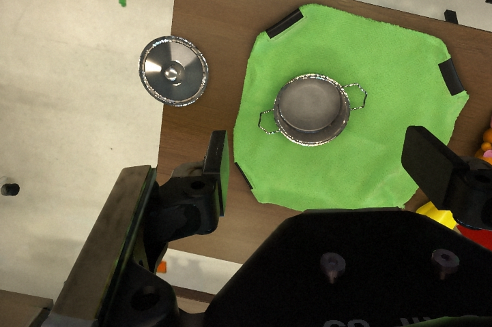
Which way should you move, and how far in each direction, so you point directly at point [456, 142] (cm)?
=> right by 25.3 centimetres and down by 13.1 centimetres
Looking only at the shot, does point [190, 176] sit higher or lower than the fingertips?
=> lower
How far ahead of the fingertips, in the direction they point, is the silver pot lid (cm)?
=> 28.7 centimetres
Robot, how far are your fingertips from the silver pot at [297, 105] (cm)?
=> 28.4 centimetres
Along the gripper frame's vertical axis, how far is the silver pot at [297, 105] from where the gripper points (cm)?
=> down by 8.2 centimetres
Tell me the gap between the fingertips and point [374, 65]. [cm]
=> 29.5 centimetres
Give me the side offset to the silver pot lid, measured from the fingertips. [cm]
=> left by 13.0 centimetres
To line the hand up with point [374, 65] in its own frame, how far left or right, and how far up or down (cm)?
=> right by 12.7 centimetres and down by 2.5 centimetres
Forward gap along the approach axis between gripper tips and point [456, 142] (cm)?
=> 25.1 centimetres
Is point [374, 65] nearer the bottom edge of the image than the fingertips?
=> no
